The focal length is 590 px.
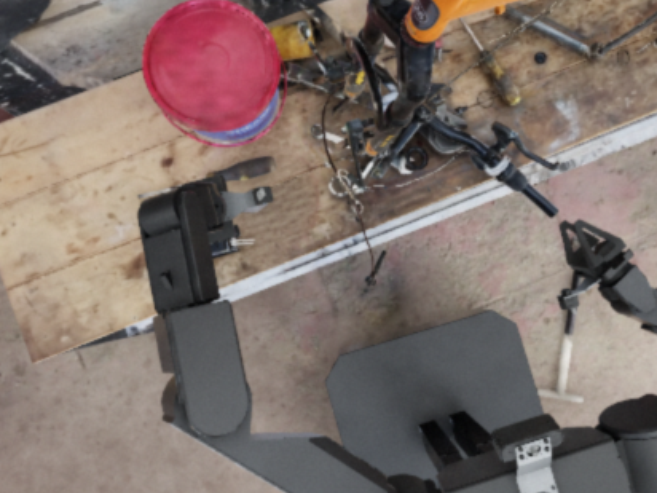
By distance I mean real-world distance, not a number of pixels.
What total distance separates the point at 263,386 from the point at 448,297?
2.297 ft

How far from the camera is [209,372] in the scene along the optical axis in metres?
0.743

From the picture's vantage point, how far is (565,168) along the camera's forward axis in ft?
6.268

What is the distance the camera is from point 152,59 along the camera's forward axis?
92.4cm

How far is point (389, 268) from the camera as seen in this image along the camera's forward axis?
2.030 m

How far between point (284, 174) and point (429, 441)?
852 mm

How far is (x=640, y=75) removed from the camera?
43.94 inches

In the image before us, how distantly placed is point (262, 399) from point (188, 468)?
0.325 meters

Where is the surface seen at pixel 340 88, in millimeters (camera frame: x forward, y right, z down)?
(1110, 24, -297)

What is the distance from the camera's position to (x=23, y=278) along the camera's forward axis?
1098 millimetres

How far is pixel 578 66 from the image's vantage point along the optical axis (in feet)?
3.671

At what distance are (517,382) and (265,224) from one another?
104.2 centimetres

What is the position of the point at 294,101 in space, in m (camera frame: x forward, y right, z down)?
(1.119, -0.063, -0.274)

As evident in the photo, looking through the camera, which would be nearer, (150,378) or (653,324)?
(653,324)

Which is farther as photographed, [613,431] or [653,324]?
[653,324]

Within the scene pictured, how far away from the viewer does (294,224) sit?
1100mm

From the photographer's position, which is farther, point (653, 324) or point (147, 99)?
point (147, 99)

